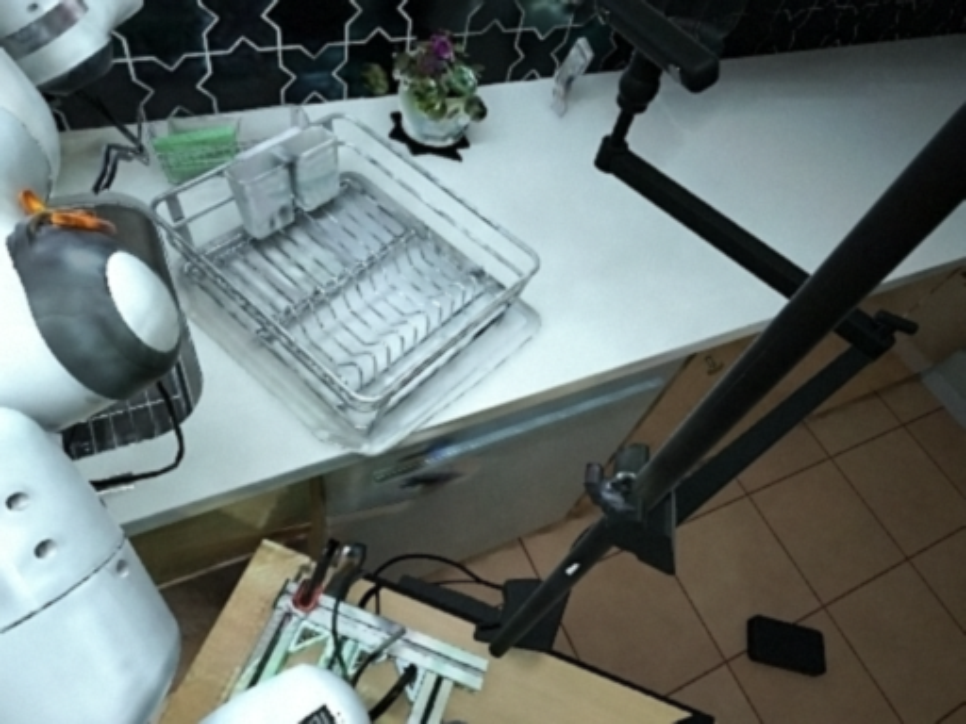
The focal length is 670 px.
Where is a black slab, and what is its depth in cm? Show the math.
Location: (783, 643)
Endpoints: (747, 636), (824, 655)
Span in the image = sqrt((824 - 747)^2 + (655 - 636)^2) = 79 px
Actual span: about 19.1 cm
Distance from the camera = focal length * actual span / span in the image = 670 * 19.1 / 79 = 162.0 cm
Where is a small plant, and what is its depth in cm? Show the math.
Location: (433, 97)
Endpoints: (436, 30), (442, 146)
Span in the image = sqrt((442 - 436)^2 + (146 - 30)^2) = 116 px
Actual span: about 17.8 cm
Distance from the camera = focal length * actual span / span in the image = 670 * 17.8 / 116 = 102.8 cm
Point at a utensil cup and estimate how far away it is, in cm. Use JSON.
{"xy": [261, 181], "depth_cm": 83.6}
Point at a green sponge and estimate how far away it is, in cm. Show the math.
Location: (185, 140)
Endpoints: (154, 147), (235, 134)
Span in the image = sqrt((235 - 154)^2 + (147 - 134)^2) = 82 px
Actual span: about 10.8 cm
Distance from the camera = focal length * actual span / span in the image = 670 * 10.8 / 82 = 88.2 cm
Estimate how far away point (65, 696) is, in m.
0.34
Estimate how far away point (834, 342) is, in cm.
141.9
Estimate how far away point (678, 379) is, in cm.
117.0
